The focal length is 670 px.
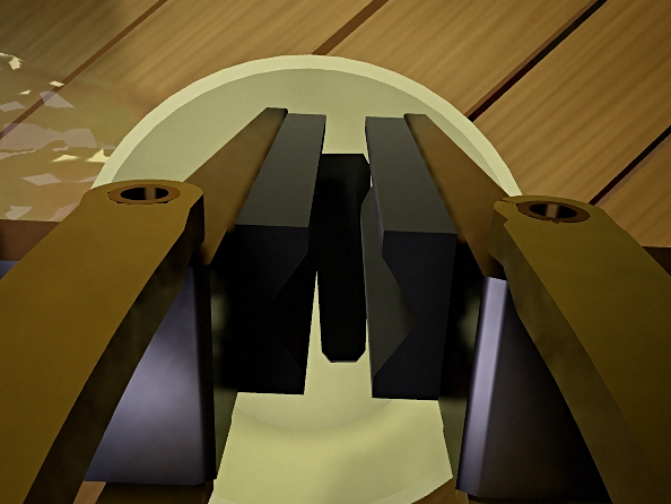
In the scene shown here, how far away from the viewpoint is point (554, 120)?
0.204m

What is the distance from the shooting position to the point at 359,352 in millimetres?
128

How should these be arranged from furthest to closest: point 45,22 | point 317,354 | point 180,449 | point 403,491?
point 45,22
point 317,354
point 403,491
point 180,449

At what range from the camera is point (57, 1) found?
0.206 meters

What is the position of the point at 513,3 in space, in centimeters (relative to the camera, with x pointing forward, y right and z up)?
(20.9, 5.6, 7.7)

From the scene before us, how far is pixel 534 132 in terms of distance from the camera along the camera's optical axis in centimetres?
20.3

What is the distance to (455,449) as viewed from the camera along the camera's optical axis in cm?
6.4

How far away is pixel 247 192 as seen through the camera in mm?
77

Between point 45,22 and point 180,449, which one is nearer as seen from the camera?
point 180,449

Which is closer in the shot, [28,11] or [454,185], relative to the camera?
[454,185]

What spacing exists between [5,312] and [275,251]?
0.035 metres

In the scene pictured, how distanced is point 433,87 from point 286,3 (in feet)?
0.172

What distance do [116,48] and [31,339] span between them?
0.626 feet

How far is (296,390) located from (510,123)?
0.496ft

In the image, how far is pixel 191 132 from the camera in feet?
0.491

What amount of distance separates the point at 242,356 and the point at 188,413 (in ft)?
0.048

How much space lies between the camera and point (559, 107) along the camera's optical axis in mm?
205

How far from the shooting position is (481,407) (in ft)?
0.194

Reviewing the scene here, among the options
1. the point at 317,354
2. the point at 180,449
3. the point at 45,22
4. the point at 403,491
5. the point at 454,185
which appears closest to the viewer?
the point at 180,449

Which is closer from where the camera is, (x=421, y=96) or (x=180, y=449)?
(x=180, y=449)

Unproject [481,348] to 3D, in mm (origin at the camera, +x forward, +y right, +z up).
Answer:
(57, 13, -8)

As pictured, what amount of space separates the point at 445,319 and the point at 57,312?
0.146 feet

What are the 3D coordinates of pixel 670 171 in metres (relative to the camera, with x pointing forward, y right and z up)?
(0.203, 0.102, 0.025)
